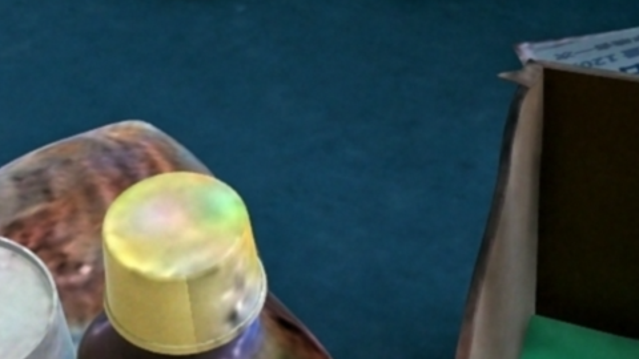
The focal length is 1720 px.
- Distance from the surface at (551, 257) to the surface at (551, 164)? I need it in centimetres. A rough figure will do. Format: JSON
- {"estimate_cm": 4}
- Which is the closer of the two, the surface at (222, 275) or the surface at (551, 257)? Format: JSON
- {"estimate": "surface at (222, 275)"}
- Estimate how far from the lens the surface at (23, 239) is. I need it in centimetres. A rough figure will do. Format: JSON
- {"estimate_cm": 59}
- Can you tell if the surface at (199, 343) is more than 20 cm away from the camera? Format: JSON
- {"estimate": true}
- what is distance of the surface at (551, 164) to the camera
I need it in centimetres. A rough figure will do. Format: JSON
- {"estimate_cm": 54}
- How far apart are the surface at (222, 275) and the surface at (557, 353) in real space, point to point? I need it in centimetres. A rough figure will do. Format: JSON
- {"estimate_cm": 23}
